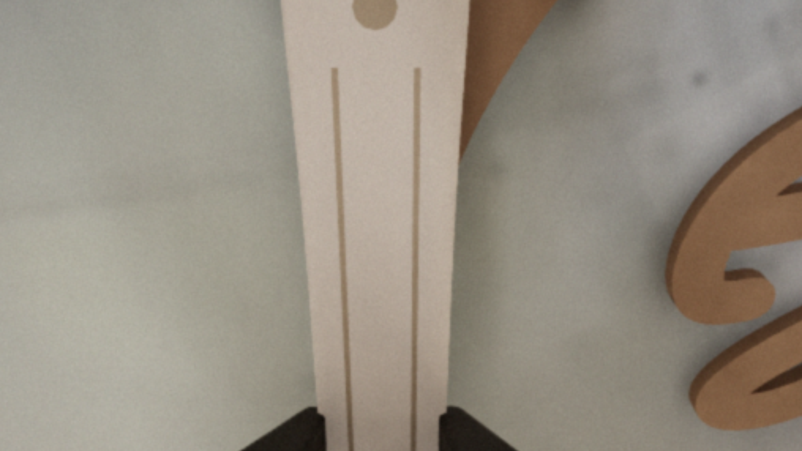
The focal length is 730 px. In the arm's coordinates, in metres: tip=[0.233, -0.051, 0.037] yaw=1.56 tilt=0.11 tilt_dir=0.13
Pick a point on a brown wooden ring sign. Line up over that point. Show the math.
Brown wooden ring sign: pixel (796, 145)
Where the gripper would land: (383, 350)
Error right in the picture: about 0.055 m
Error up in the picture: about 0.033 m
Picture right, in the arm's axes = (cos(yaw), sin(yaw)) = (cos(1.56), sin(1.56)) = (0.011, 1.000)
Picture up, in the arm's axes = (-sin(yaw), cos(yaw)) = (-1.000, 0.011)
Move = error right * picture right + error up * picture up = 0.055 * (0.011, 1.000) + 0.033 * (-1.000, 0.011) = (-0.032, 0.055) m
Target = tip + move = (0.233, -0.051) + (-0.032, 0.055) = (0.201, 0.004) m
Distance to move = sqrt((-0.032)^2 + 0.055^2) = 0.064 m
Lined up before the move (within 0.02 m)? 0.064 >= 0.02, so no
